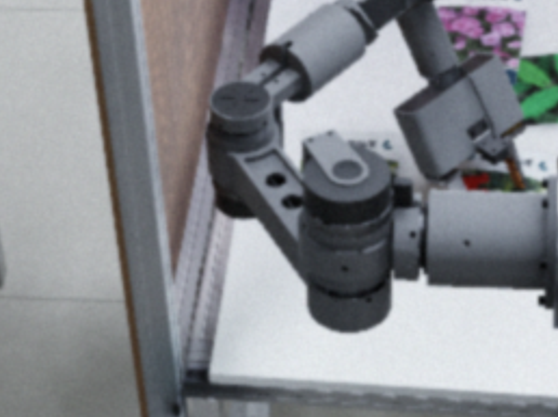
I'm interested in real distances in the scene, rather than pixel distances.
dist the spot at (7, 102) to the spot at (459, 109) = 1.4m
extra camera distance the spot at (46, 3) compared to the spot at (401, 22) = 1.4m
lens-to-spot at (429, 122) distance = 3.0m
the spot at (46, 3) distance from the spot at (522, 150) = 1.4m
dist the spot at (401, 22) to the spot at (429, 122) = 0.1m
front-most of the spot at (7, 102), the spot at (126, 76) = the spot at (126, 76)
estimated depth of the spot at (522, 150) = 3.1m
